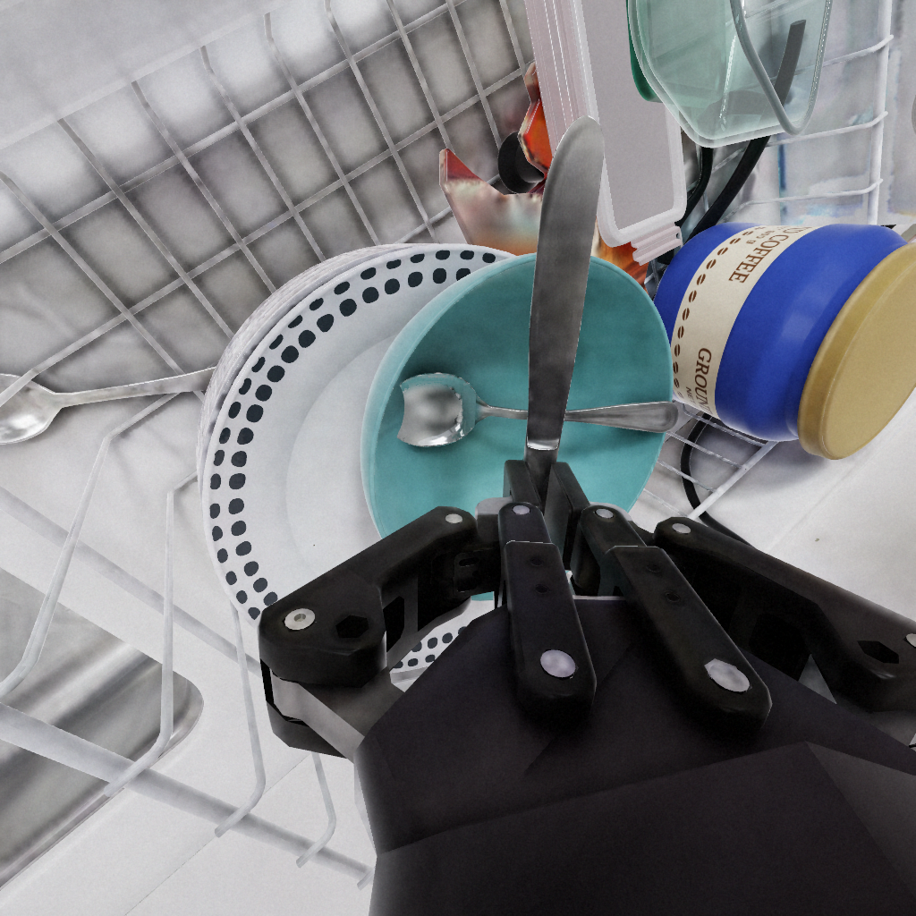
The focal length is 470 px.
The Euclidean distance from the gripper fingertips to the white dish rack at <72, 47> is 21 cm.
The lateral move that lines the hand up with the steel spoon at <39, 410> is 25 cm left.
From where the picture was taken, the silver spoon at <436, 419> is about 26 cm away.
To grasp the silver spoon at <436, 419>, the jaws have to slide left.
Looking down the gripper's axis, the fingertips are behind the steel spoon at <39, 410> by 8 cm.
